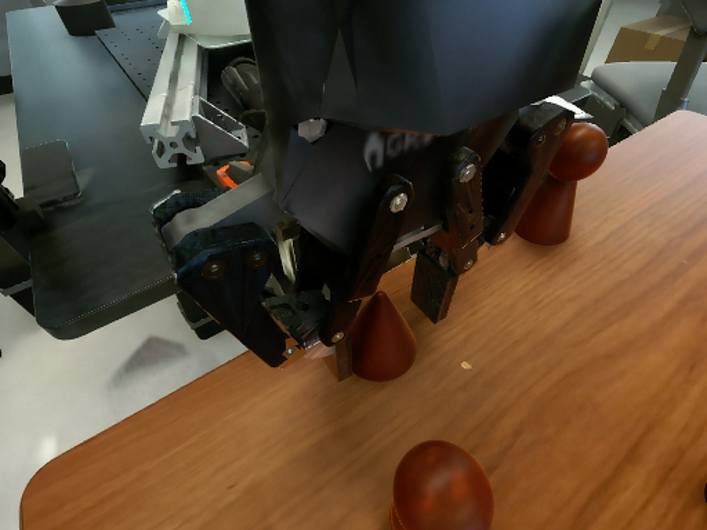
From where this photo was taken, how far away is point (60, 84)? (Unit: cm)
48
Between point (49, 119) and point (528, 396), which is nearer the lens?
point (528, 396)
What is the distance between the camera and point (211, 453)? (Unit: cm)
15
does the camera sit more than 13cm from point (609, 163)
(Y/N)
Y
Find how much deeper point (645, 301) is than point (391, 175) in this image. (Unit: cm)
11
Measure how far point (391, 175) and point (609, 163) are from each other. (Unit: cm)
30
